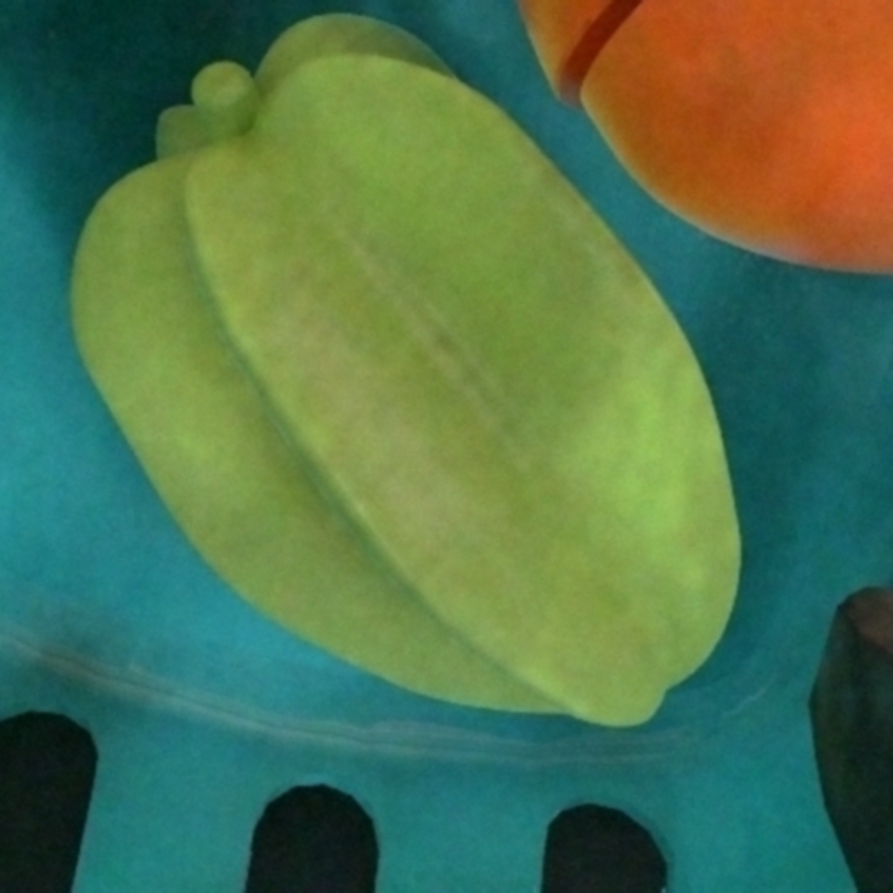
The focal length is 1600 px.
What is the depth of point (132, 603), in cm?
18.2
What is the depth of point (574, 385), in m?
0.134
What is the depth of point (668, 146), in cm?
11.4
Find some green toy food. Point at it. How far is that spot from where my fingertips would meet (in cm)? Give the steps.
Where the fingertips would meet: at (335, 703), depth ≈ 10.1 cm
Green toy food: at (510, 456), depth ≈ 13.7 cm
Forward = object depth − fingertip depth = 13.7 − 10.1 = 3.6 cm
Right of the fingertips ≈ 1.2 cm
Down from the fingertips ≈ -1.5 cm
Total distance = √(forward² + right² + down²) = √(3.6² + 1.2² + (-1.5)²) = 4.1 cm
